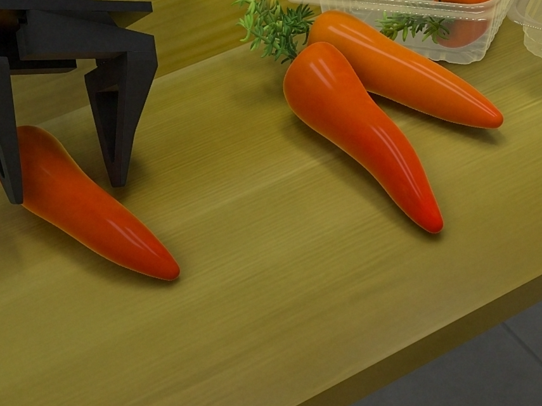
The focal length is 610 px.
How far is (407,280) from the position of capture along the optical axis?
29.2 cm

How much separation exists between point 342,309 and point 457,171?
0.366 feet

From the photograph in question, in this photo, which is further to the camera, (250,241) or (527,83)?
(527,83)

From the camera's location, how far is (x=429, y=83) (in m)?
0.362

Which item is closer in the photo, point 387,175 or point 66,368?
point 66,368

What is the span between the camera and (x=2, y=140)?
12.01 inches

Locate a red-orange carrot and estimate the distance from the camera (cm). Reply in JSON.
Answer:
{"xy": [325, 97], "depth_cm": 35.1}

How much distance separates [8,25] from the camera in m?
0.326

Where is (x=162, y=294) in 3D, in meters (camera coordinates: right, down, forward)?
(-0.055, 0.046, 0.310)

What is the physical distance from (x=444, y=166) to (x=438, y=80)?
0.177 ft

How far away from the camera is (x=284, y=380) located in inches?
10.41

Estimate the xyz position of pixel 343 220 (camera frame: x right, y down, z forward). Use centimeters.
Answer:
(3.9, 0.9, 32.7)

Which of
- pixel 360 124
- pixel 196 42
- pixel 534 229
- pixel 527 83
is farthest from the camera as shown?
pixel 196 42

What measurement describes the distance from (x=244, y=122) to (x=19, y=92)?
0.659ft

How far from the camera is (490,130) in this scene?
1.184ft

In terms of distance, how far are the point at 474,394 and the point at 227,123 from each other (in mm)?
805

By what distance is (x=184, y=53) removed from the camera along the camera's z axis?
1.600 ft

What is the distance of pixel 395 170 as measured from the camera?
0.313m
